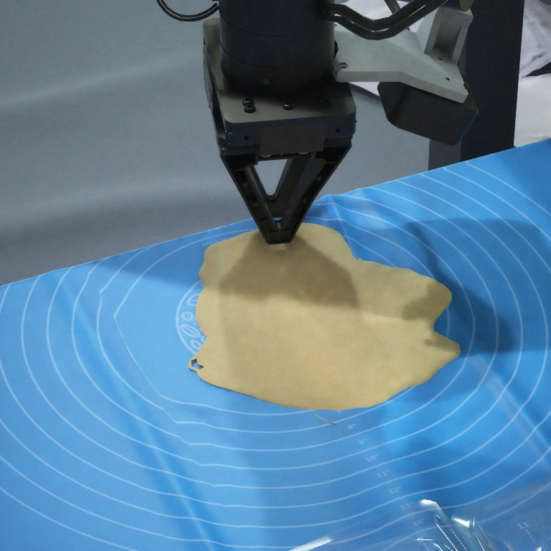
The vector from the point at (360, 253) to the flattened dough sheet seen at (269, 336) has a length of 8 cm.
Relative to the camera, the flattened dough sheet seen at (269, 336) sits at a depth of 99 cm.
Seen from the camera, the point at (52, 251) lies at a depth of 141 cm.
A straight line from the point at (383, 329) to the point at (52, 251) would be 47 cm long.
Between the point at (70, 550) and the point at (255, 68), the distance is 26 cm.
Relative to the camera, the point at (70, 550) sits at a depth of 87 cm.
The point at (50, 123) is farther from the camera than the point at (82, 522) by 64 cm.
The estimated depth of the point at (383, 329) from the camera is 99 cm.
